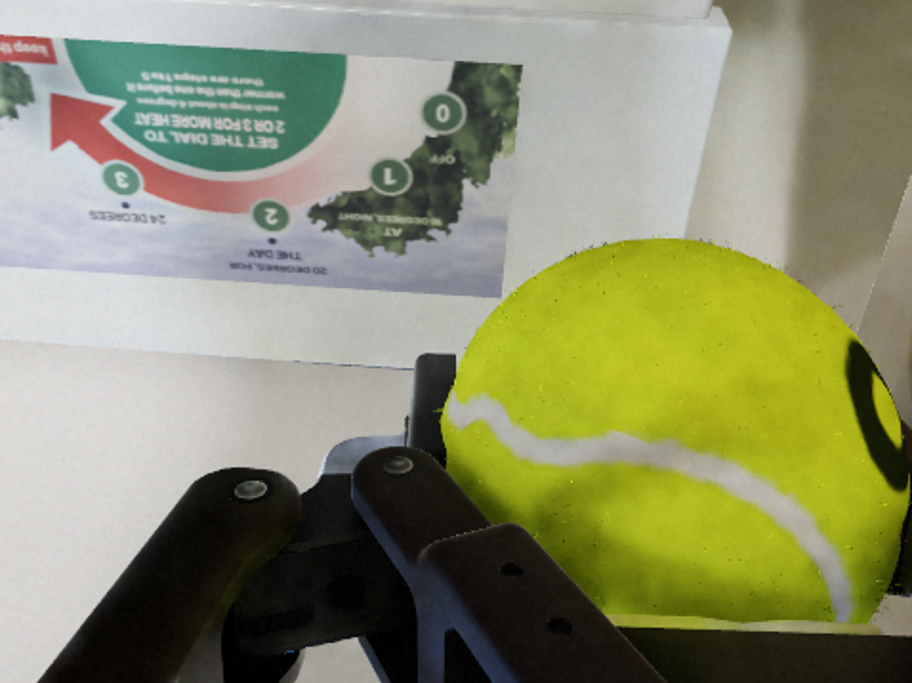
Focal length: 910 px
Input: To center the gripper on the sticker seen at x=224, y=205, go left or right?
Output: left
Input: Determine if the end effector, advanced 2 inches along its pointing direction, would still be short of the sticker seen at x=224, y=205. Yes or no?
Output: yes
